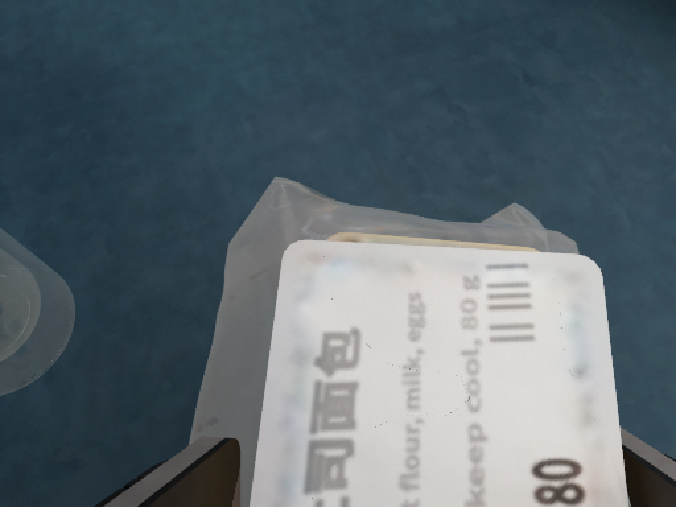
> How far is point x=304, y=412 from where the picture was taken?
104 millimetres
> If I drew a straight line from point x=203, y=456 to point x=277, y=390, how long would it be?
18 millimetres
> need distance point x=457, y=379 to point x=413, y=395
9 millimetres
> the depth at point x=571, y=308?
111 millimetres
